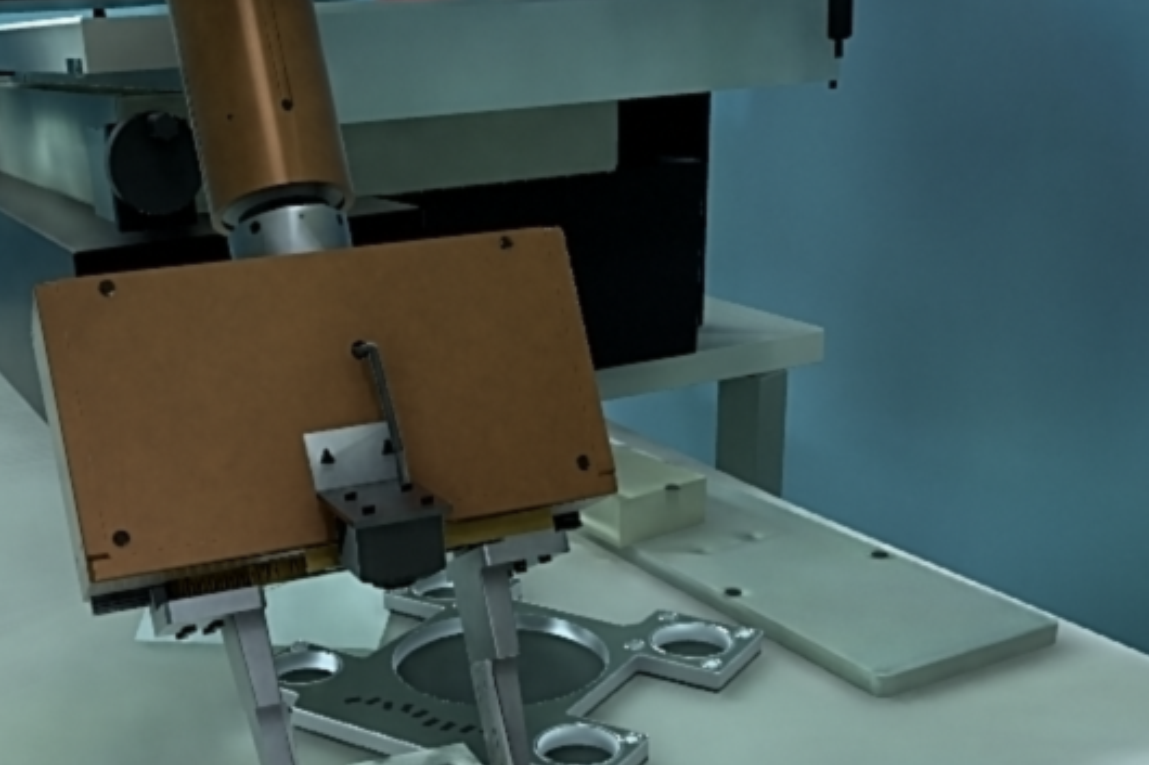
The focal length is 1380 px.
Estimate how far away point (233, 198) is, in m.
0.397
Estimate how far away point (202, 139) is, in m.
0.404
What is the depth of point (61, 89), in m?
0.873
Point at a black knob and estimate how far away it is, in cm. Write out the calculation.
Position in the image: (157, 178)
Edge pixels: (140, 110), (161, 214)
Size in the image = √((161 − 140)² + (214 − 110)²) = 106 px
True size ≈ 5.1 cm
Distance = focal length × true size / size in the image = 1380 × 5.1 / 106 = 66.4 cm
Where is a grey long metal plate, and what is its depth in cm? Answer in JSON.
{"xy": [872, 605], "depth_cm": 54.9}
